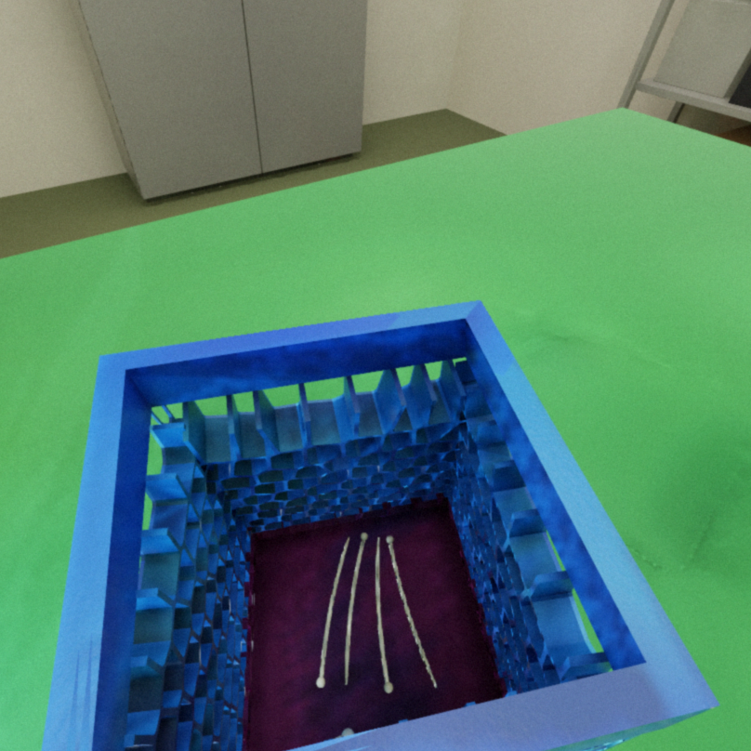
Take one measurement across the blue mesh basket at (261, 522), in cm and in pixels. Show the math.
True size: about 9.7 cm
Edges: (49, 696), (572, 455)
Size in pixels = sqrt((572 - 49)^2 + (696 - 455)^2) = 576 px
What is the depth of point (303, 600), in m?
0.223
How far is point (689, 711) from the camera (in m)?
0.061
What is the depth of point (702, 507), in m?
0.263
